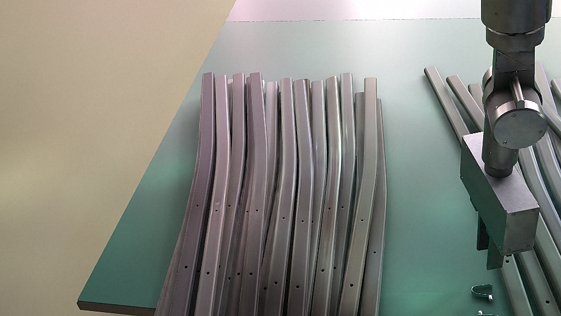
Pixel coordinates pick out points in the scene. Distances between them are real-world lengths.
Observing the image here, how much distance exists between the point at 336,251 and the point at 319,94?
0.44m

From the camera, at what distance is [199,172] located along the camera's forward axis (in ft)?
4.11

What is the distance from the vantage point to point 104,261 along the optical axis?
1.20 metres

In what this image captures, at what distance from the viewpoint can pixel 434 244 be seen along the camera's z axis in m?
1.12

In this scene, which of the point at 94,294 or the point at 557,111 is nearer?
the point at 94,294

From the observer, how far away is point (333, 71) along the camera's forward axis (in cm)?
156.7

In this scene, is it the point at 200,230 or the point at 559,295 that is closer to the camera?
the point at 559,295

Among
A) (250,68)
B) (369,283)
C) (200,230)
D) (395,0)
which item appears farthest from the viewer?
(395,0)

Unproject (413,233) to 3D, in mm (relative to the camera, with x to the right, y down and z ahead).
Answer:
(233, 133, 1149)

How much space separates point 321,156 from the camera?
128.9 centimetres

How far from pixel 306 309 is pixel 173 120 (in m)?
0.65

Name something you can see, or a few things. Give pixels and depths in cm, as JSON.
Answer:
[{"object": "grey metal bar", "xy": [289, 129], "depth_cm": 134.0}]

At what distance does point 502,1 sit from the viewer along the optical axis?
66.4 centimetres

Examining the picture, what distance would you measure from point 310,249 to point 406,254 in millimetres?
164

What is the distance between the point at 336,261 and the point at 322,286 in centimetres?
6.9

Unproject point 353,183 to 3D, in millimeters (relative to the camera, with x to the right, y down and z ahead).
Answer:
(138, 49, 1247)

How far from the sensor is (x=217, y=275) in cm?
106.2

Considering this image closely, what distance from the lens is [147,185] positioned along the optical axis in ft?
4.41
